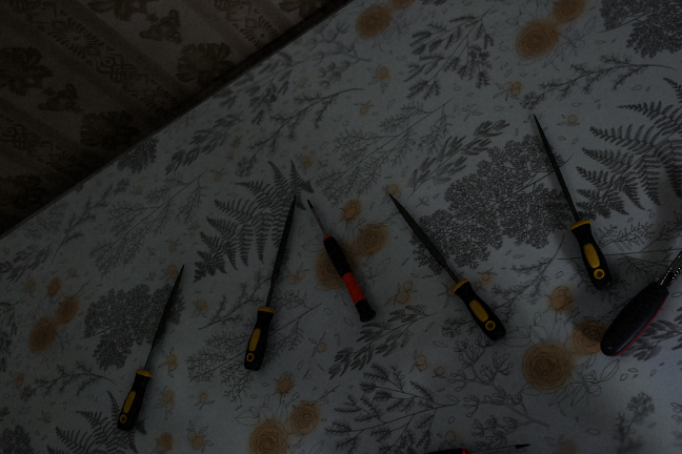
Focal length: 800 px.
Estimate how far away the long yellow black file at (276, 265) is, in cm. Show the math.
Actual size: about 17.7 cm
Opposite edges: (251, 370), (294, 195)
Apparent size = sqrt((294 - 251)^2 + (370 - 195)^2) = 180 px
Distance = focal length * actual size / apparent size = 800 * 17.7 / 180 = 78.7 cm
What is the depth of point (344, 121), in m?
0.803
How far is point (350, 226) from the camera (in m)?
0.758
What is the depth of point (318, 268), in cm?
75.8
